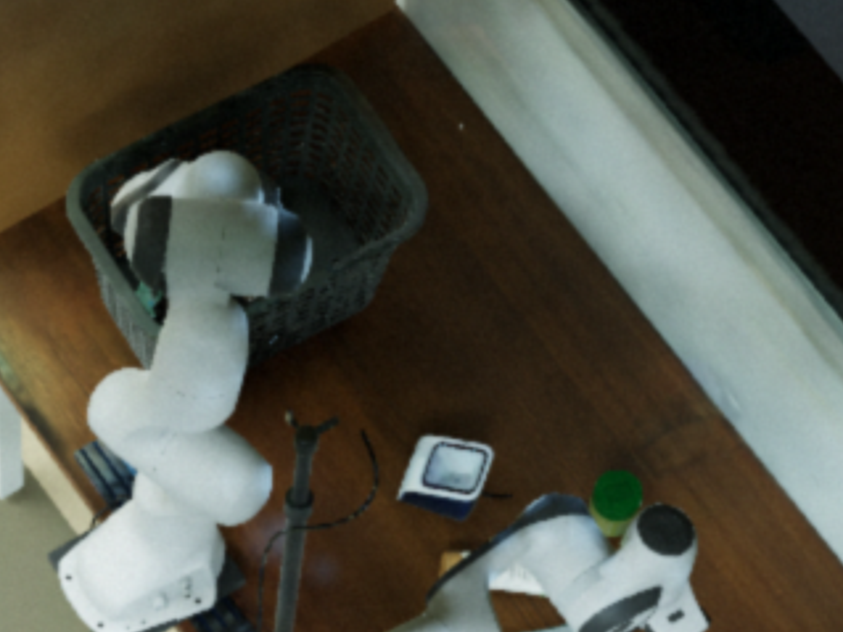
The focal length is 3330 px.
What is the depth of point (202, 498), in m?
4.11
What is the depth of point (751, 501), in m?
4.61
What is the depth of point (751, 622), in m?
4.53
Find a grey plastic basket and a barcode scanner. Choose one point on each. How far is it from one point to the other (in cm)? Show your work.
Grey plastic basket: at (355, 271), depth: about 448.9 cm
Barcode scanner: at (458, 464), depth: about 454.0 cm
Offset in the image plane: about 29.6 cm
Depth offset = 454.0 - 448.9 = 5.1 cm
Distance = sqrt(offset in the image plane^2 + depth offset^2) = sqrt(29.6^2 + 5.1^2) = 30.0 cm
